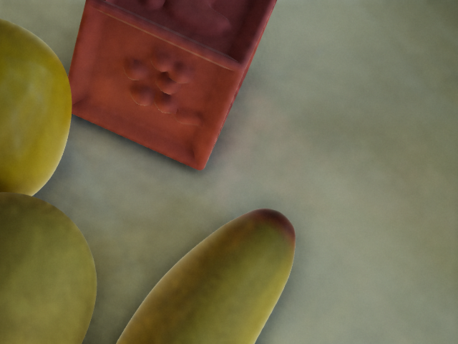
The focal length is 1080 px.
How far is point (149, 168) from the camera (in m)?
0.37
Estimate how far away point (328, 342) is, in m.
0.34
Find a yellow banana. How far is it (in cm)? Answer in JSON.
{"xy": [232, 307], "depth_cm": 30.5}
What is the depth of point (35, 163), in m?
0.32
